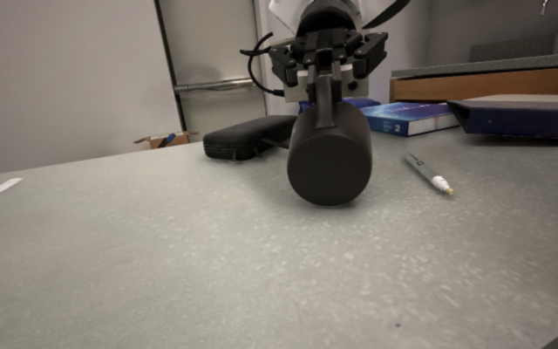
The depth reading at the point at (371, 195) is 263 millimetres.
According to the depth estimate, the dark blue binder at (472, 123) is 372 millimetres from the camera.
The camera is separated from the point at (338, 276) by 162 millimetres.
